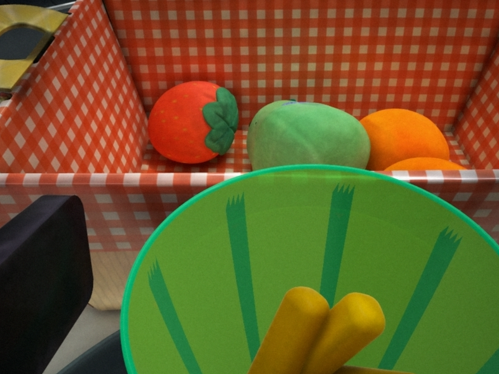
> am i left of the spot at pixel (74, 117)
No.
> am i left of the toy chip at (331, 351)
Yes.
> am i left of the strawberry plush toy at (192, 116)
No.
> am i left of the spot at pixel (198, 176)
No.
> How far is the spot at pixel (270, 134) laterally from where the fingertips are? (in inches) Count right as positive.
-0.2
